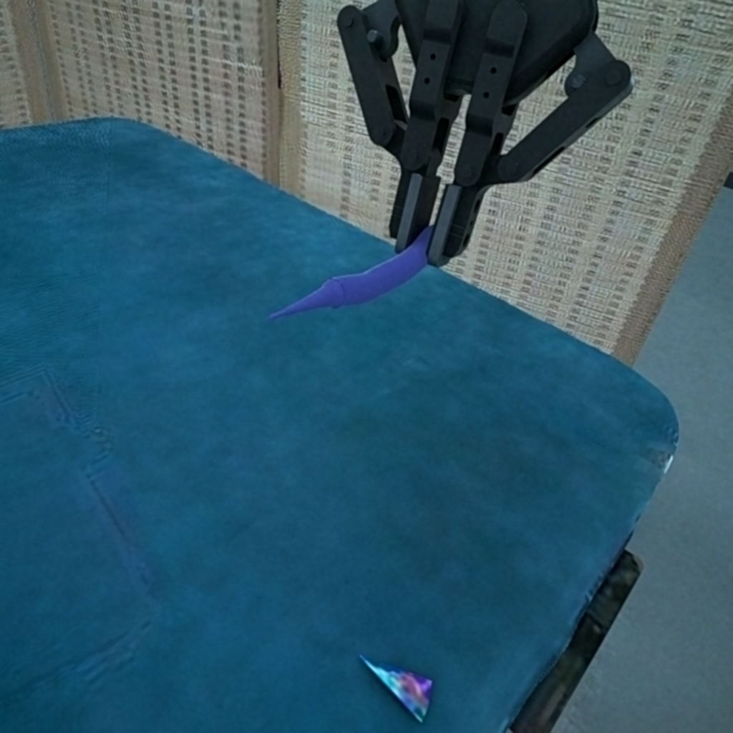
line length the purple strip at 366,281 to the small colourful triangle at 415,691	0.16 m
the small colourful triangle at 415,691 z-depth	0.22 m
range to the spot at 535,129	0.24 m
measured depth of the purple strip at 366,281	0.24 m
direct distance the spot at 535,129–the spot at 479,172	0.03 m
